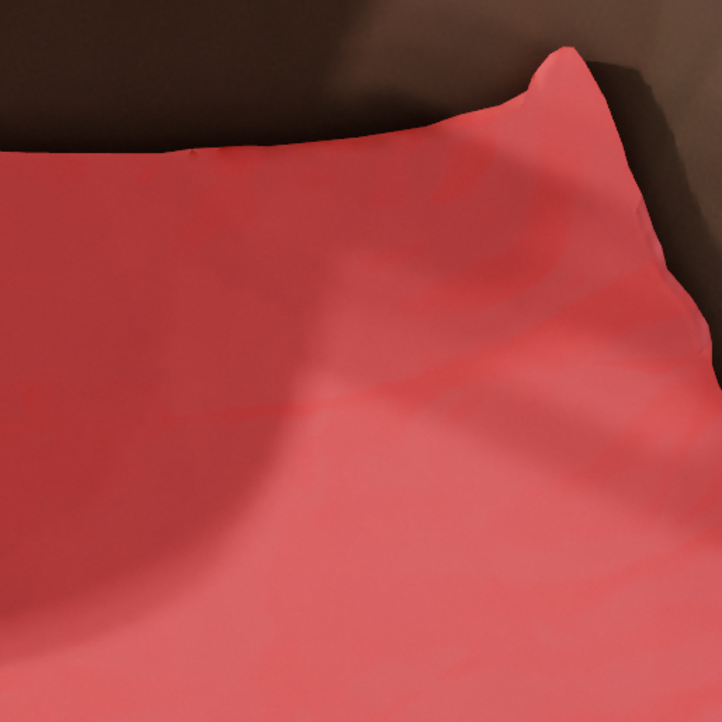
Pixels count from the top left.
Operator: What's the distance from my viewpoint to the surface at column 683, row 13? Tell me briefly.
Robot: The depth is 0.314 m.
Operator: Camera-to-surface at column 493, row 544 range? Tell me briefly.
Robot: The surface at column 493, row 544 sits about 0.293 m away.
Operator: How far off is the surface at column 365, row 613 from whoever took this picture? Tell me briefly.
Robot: Close to 0.290 m.
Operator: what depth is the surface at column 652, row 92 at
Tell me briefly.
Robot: I'd say 0.312 m.
